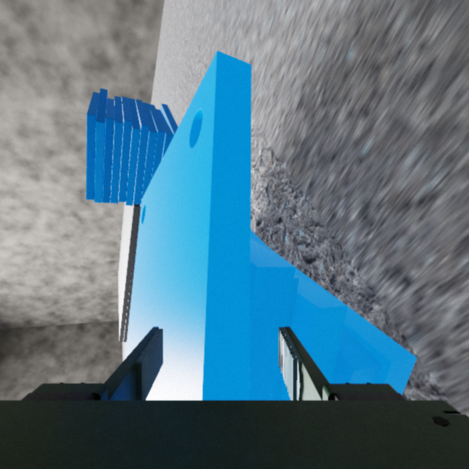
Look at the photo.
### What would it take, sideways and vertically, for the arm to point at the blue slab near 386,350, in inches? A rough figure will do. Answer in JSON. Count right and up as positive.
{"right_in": 6, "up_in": -2}

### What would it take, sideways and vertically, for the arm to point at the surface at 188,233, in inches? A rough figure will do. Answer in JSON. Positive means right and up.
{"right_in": -1, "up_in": 3}

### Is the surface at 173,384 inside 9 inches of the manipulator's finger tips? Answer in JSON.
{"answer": true}

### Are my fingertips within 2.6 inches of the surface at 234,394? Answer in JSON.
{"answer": true}

